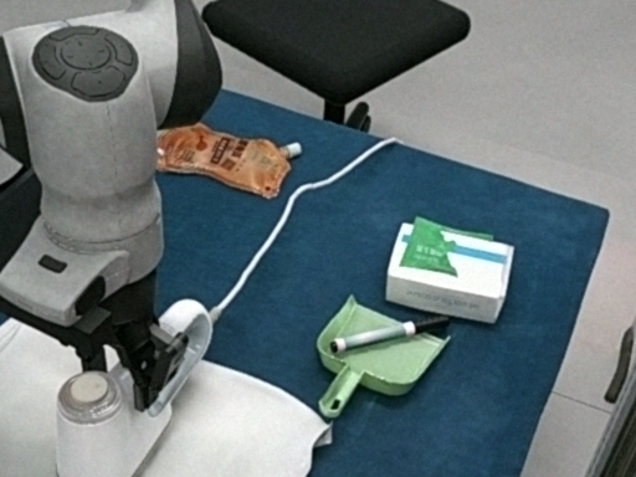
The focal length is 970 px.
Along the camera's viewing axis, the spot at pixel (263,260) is 1.16 metres out.
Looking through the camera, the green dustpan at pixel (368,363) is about 1.04 metres away.
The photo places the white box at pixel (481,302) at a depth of 1.08 metres.
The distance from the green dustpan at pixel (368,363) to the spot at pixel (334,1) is 1.22 metres.
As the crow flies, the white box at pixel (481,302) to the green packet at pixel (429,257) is 0.08 metres.
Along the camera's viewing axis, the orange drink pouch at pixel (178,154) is 1.28 metres out.
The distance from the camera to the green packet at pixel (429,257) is 1.11 metres.
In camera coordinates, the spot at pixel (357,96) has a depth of 1.89 metres.
